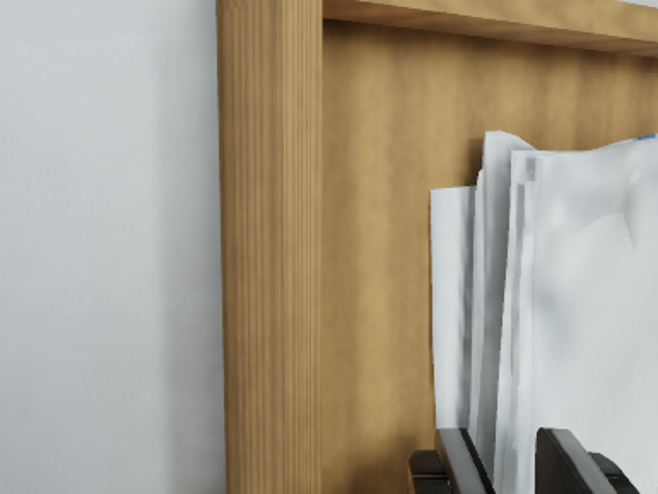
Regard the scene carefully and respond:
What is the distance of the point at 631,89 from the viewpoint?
0.683 feet

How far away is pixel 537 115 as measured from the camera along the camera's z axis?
18.7 cm

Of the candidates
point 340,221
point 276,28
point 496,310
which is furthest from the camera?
point 496,310

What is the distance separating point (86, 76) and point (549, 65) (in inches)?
4.56

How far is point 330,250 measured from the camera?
0.154 m

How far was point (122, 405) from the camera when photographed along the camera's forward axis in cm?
14.0

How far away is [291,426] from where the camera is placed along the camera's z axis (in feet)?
0.435

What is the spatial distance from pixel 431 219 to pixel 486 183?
1.6cm

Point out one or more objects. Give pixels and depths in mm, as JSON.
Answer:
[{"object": "wooden tray", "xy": [250, 123], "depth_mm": 134}]

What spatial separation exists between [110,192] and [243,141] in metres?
0.027

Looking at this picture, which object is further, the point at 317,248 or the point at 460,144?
the point at 460,144

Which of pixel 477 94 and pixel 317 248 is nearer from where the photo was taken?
pixel 317 248

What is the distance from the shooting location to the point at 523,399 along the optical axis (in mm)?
174

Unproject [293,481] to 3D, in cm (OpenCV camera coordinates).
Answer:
(-0.7, 4.4, 13.4)

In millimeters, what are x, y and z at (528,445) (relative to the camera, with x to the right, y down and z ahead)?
(48, 48, 176)

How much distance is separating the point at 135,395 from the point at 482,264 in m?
0.086

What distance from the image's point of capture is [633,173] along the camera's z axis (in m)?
0.193

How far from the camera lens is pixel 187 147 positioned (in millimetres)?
142
